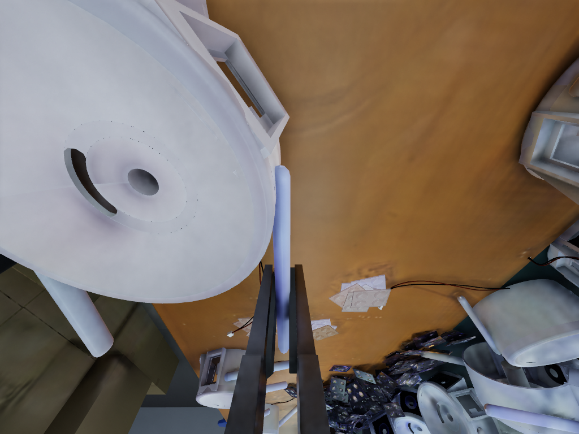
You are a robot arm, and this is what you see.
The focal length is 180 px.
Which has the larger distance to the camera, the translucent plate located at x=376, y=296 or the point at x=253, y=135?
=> The translucent plate located at x=376, y=296.
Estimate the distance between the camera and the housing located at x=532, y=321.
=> About 18.6 cm.
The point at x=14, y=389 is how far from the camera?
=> About 77.8 cm.
